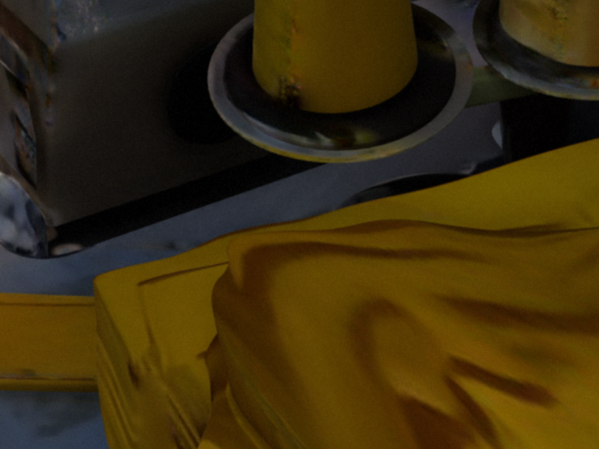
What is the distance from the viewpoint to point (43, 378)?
106.5 cm

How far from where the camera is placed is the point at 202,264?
93.1 centimetres

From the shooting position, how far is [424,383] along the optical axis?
0.786 metres

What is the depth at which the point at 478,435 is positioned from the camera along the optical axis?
30.36 inches

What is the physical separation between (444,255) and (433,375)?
0.207 ft

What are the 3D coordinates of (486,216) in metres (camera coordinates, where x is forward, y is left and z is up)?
(0.951, -0.080, 0.003)

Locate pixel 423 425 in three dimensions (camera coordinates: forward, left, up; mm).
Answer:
(777, -44, -70)

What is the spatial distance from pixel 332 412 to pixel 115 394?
0.157 metres

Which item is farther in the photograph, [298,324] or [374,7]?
[374,7]

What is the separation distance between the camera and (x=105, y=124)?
1153mm

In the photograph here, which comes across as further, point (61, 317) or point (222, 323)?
point (61, 317)

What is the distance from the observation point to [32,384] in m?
1.065

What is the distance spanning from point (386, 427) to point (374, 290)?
57 mm

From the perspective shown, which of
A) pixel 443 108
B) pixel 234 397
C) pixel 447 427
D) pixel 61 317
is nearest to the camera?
pixel 447 427

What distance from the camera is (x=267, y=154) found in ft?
4.039

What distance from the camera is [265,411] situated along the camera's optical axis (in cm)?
80.2

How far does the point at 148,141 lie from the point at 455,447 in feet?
1.460
